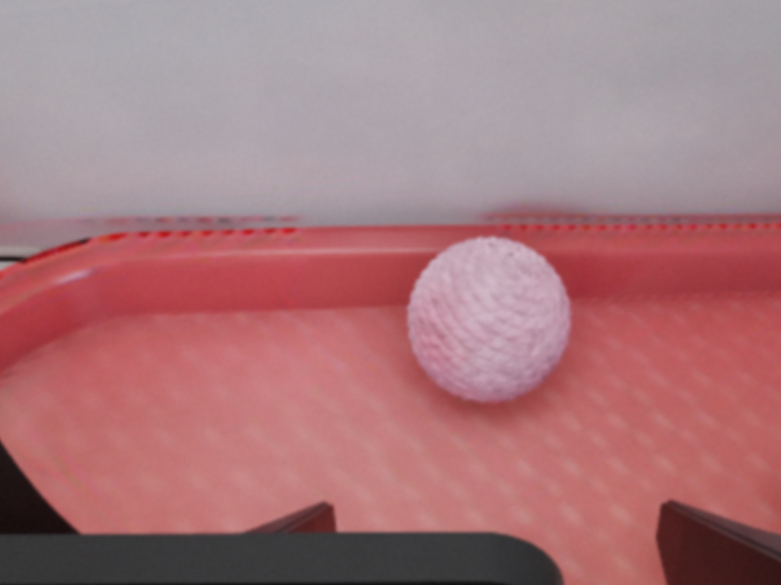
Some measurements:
> What distance lies between the pink ball at (457, 316) and the tips of the gripper, in centimetres? Number only.
4.3
> How far away from the fingertips is pixel (670, 234), in centimetres? Number only.
8.9
> how far is pixel (137, 361) away from the gripper tips
Answer in centimetres. Number only.
10.7
